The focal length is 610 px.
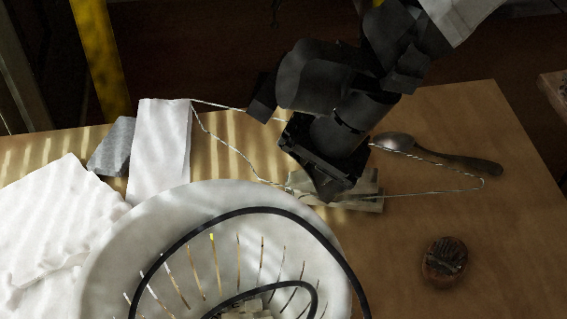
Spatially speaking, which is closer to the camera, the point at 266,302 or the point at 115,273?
the point at 115,273

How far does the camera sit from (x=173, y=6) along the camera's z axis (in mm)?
2498

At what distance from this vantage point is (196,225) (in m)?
0.681

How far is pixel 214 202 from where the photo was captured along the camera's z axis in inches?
26.14

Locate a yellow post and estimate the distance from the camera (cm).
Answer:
(101, 64), 129.0 cm

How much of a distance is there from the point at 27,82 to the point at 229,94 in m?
0.701

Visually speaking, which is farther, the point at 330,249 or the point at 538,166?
the point at 538,166

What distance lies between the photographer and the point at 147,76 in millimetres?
2196

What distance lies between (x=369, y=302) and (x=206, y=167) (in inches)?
12.23

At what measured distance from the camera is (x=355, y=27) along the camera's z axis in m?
2.363

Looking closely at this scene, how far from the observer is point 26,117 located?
156.6 cm

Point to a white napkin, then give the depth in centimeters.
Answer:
[30, 219], 82.1 centimeters

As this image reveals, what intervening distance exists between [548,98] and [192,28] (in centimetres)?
165.0

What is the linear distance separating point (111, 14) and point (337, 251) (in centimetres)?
212.5

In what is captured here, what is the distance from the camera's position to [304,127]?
68.5 centimetres

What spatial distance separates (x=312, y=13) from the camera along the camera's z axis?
2.437 m

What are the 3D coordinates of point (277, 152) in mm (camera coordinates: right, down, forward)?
(-7, -10, 907)

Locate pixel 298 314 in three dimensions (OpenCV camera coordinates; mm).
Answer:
(17, 173, 688)

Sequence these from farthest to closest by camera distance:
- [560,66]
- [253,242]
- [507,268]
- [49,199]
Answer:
[560,66]
[49,199]
[507,268]
[253,242]
